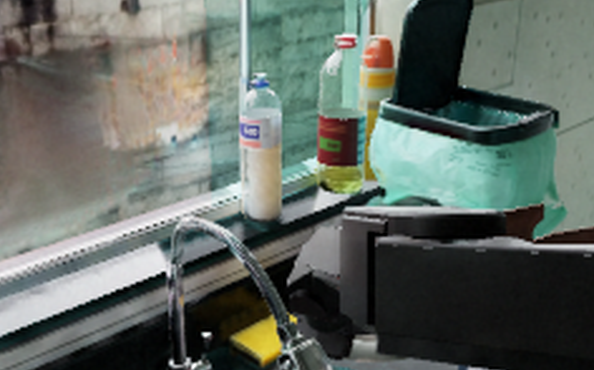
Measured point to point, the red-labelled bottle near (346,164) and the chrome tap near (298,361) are 0.55 m apart.
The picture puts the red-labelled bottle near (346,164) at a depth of 1.31 m.
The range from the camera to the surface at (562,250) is 0.49 m.
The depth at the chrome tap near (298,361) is 0.80 m.
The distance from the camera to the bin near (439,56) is 1.29 m.
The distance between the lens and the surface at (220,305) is 1.12 m.
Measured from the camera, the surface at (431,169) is 1.19 m away.
